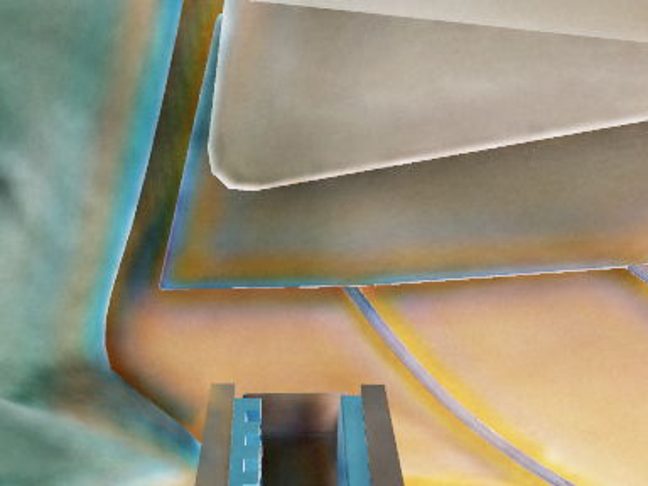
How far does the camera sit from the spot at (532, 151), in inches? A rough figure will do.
I'd say 5 in.

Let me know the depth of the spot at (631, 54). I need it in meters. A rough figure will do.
Roughly 0.10 m.

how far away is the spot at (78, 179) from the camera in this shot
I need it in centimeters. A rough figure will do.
The depth is 10 cm.

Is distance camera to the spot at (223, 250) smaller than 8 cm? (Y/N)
N

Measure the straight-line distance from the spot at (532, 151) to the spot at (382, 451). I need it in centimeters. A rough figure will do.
Approximately 6 cm.

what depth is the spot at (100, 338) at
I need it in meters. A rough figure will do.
It's roughly 0.13 m from the lens.

